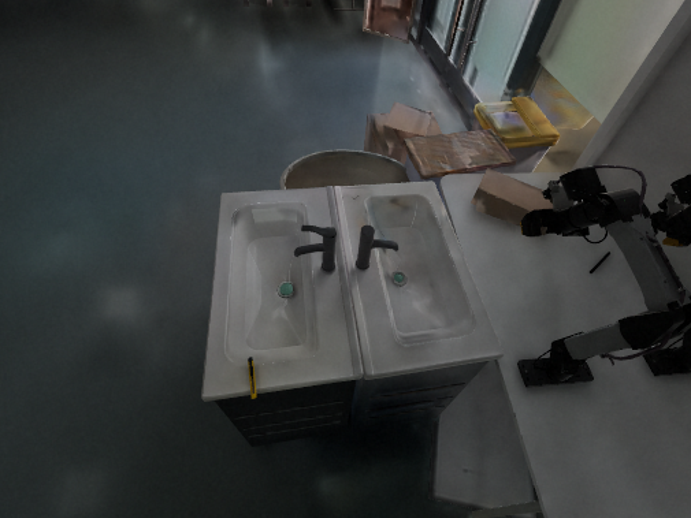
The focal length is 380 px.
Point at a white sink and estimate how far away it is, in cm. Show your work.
Pixel: (422, 269)
Edges: (348, 283), (467, 264)
Span in pixels = √((467 - 348)² + (283 - 264)²) = 121 px
True span ≈ 40.5 cm
Distance = focal length · true span / span in pixels = 380 · 40.5 / 121 = 127.2 cm
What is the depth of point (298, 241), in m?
1.39
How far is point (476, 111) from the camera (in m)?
2.26
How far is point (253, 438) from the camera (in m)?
1.43
